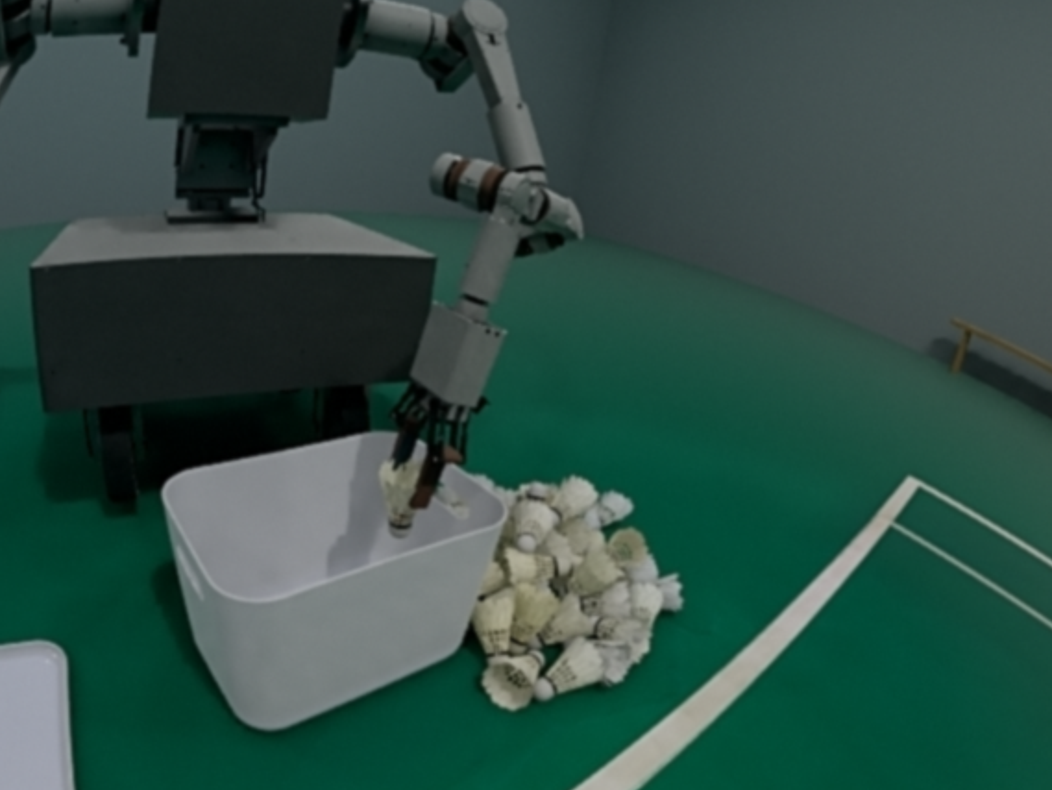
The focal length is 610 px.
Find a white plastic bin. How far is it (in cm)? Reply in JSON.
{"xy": [281, 631], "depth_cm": 49.5}
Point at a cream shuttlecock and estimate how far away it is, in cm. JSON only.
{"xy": [531, 602], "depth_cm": 69.8}
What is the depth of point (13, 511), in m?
0.799
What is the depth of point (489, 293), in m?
0.564
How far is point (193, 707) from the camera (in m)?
0.579
